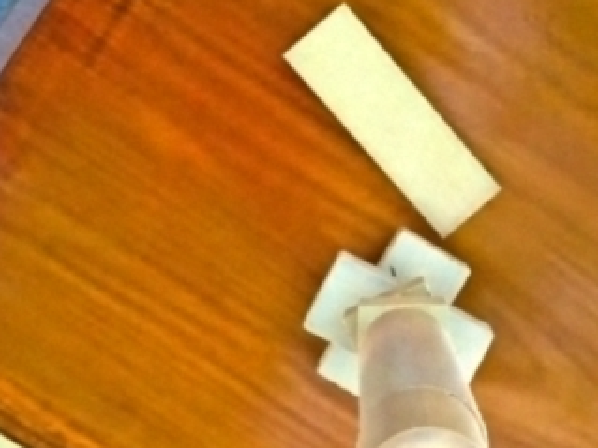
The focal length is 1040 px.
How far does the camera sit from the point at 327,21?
366 mm

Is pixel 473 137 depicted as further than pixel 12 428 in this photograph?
No

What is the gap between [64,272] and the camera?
1.317 feet

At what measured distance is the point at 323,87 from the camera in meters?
0.371

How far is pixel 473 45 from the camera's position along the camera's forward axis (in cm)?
38.1

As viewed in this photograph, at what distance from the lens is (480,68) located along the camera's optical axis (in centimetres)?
38.2

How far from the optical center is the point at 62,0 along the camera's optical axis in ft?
1.278

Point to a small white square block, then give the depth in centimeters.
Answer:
(441, 308), 33.3 centimeters

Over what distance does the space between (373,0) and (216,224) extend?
10.2 centimetres

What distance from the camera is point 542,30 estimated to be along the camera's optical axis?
1.242 ft

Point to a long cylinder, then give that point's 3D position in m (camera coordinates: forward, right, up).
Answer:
[390, 360], at (0.273, 0.024, -0.036)

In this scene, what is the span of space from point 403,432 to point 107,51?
226mm

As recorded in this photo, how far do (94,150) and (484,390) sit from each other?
0.172 meters

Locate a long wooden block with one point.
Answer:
(415, 169)

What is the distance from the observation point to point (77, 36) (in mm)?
391

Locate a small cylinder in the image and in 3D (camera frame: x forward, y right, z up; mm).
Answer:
(411, 441), at (213, 23, -44)

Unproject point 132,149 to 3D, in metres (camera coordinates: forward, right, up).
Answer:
(0.394, -0.061, 0.028)

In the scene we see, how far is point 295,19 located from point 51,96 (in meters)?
0.094

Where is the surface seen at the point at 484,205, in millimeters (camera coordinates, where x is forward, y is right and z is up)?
(388, 70, 7)
